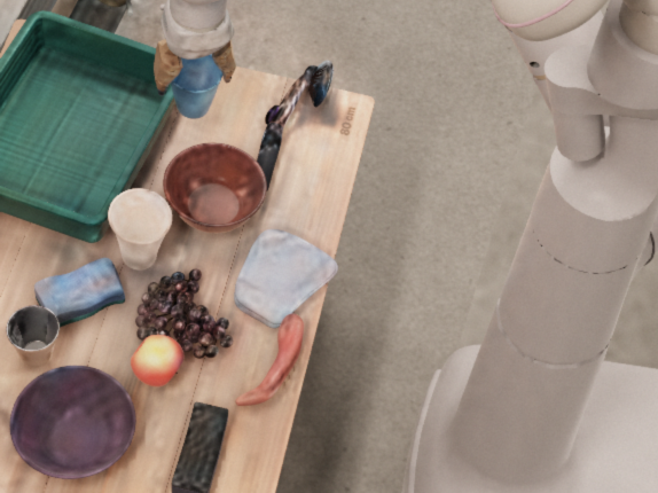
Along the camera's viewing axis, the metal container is 7.1 feet out.
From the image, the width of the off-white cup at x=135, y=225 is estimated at 0.3 feet.
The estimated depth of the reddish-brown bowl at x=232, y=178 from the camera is 7.8 feet.
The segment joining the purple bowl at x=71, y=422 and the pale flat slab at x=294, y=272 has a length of 1.3 feet.
